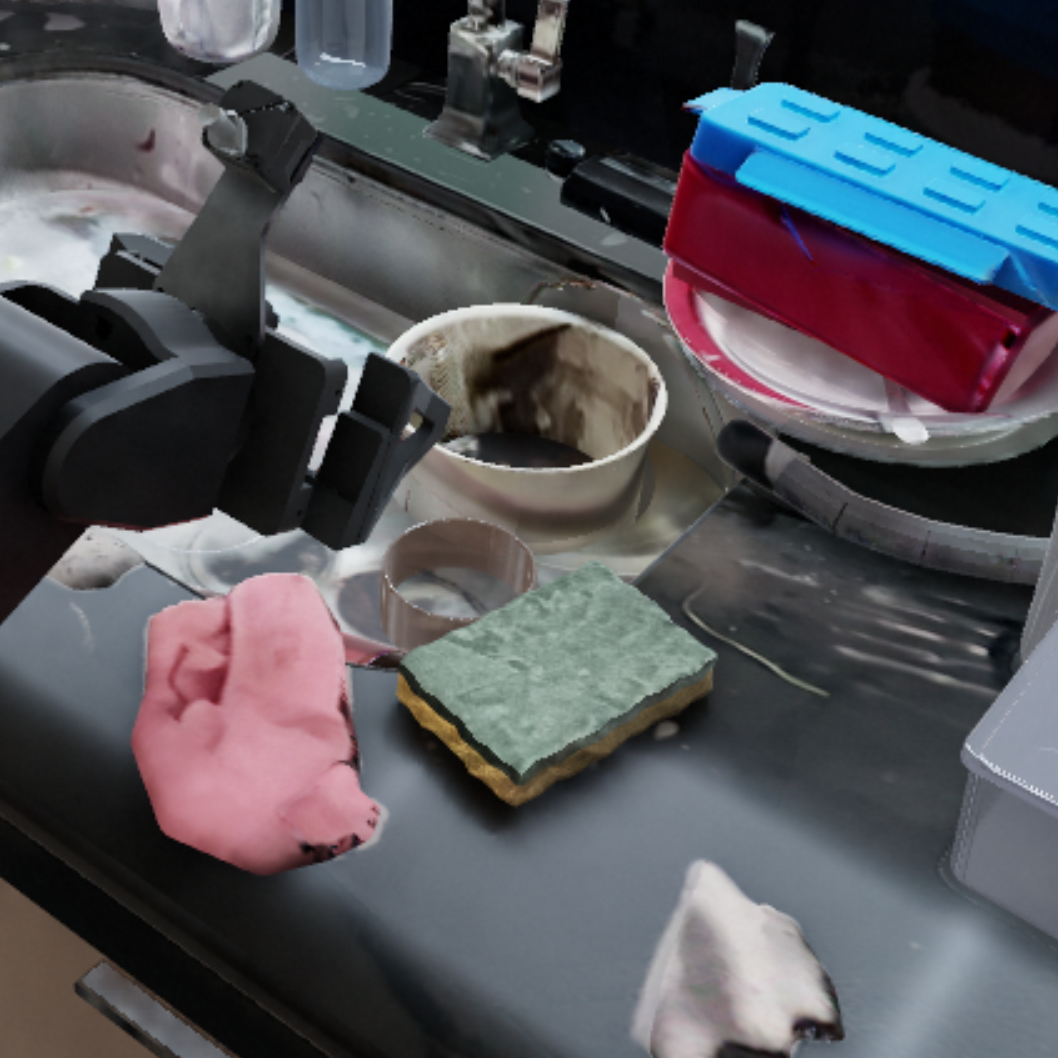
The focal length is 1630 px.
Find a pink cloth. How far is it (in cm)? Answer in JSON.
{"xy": [231, 686], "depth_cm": 63.1}
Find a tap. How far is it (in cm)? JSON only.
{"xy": [473, 108], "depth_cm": 98.4}
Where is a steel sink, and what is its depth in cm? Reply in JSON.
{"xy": [41, 146], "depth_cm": 108.2}
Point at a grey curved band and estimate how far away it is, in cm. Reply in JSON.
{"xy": [994, 561], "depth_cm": 72.0}
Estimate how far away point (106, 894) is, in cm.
58.1
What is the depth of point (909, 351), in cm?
73.0
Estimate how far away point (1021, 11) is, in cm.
82.9
